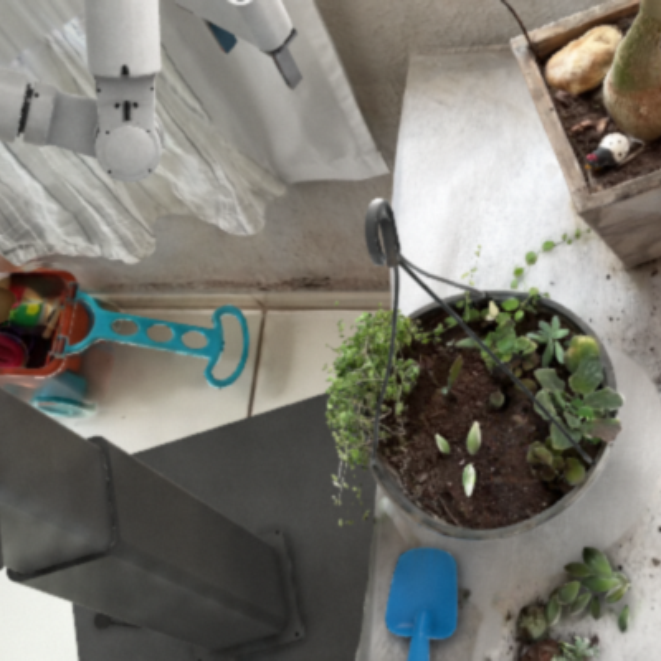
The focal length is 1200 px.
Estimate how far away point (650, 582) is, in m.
1.18
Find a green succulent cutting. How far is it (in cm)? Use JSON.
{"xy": [547, 615], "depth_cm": 118.5}
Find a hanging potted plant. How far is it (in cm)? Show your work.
Position in the image: (542, 450)
Opposite edges: (355, 335), (598, 475)
Span in pixels = sqrt((598 - 355)^2 + (475 - 335)^2) = 280 px
True span: about 27.9 cm
Distance from the camera = focal length * true span / span in pixels = 1200 * 27.9 / 280 = 119.6 cm
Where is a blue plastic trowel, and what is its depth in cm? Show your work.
Position in the image: (412, 599)
Opposite edges: (387, 603), (457, 603)
Span in pixels = 457 - 387 = 70 px
True span: about 7.3 cm
Distance from the camera = focal length * true span / span in pixels = 1200 * 7.3 / 70 = 125.1 cm
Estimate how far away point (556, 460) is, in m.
1.12
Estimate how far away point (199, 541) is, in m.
1.53
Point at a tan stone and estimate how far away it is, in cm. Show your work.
Position in the image: (587, 70)
Opposite edges: (572, 41), (601, 79)
Span in pixels = sqrt((601 - 572)^2 + (79 - 41)^2) = 48 px
True span: about 4.8 cm
Distance from the camera = focal length * true span / span in pixels = 1200 * 4.8 / 48 = 120.0 cm
